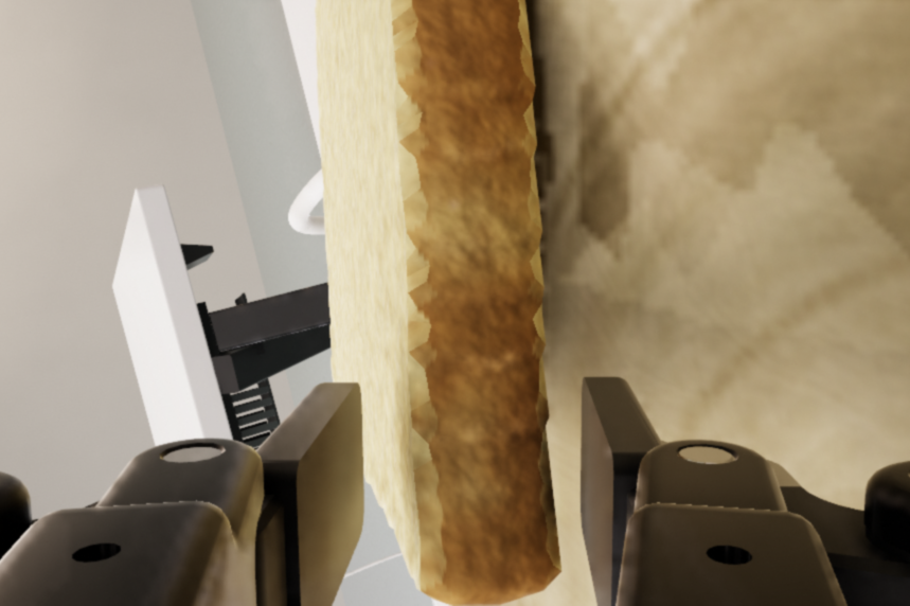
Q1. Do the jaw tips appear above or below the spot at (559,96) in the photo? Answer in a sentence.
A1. In the photo, the jaw tips are below the spot at (559,96).

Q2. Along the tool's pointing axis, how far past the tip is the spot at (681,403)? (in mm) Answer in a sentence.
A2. That'd be 16 mm.

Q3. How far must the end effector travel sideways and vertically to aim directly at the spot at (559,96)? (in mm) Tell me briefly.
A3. 13 mm to the right and 50 mm up.

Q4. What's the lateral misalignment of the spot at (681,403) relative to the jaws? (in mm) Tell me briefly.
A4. 33 mm to the right, approximately.

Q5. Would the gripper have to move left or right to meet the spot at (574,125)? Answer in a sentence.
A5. For the spot at (574,125), it's right.

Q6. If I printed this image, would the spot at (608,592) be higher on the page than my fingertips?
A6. No.

